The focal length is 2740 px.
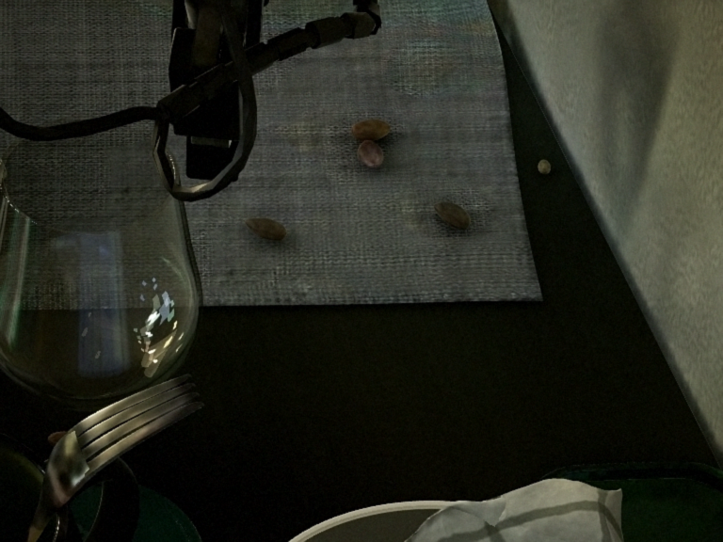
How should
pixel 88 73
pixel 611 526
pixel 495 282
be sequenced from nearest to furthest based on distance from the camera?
pixel 611 526 → pixel 495 282 → pixel 88 73

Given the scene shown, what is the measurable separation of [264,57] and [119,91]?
24.4cm

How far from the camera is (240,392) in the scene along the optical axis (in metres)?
1.119

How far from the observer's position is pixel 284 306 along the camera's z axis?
1.157 m

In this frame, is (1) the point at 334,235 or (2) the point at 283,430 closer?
(2) the point at 283,430

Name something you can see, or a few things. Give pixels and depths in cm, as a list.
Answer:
- almond (258,226): 117.8 cm
- silver fork (98,429): 91.6 cm

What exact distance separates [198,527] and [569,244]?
9.09 inches

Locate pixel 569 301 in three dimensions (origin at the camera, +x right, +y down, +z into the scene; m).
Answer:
(0.089, 0.013, 1.171)

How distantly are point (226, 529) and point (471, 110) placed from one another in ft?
0.908

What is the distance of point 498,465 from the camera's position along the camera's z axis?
110.0 cm

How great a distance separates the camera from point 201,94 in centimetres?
100.8

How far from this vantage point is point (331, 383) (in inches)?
44.34

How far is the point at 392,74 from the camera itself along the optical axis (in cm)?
127.0

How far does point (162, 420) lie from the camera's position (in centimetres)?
90.7

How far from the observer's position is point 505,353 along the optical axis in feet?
3.758

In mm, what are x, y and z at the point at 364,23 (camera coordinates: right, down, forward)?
(1, -94, 1041)

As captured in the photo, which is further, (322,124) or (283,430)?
(322,124)

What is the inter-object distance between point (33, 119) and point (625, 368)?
292mm
